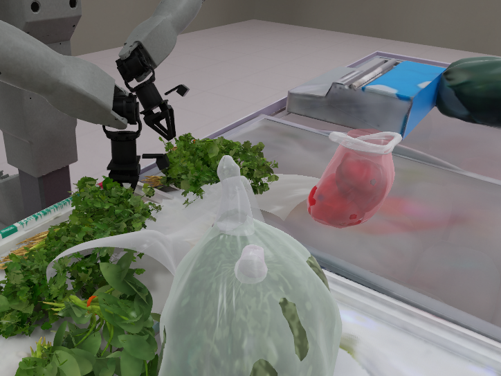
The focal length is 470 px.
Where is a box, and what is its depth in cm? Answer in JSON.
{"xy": [386, 100], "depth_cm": 160.3}
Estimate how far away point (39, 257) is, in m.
0.74
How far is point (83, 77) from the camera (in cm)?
94.8
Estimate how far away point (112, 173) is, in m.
1.05
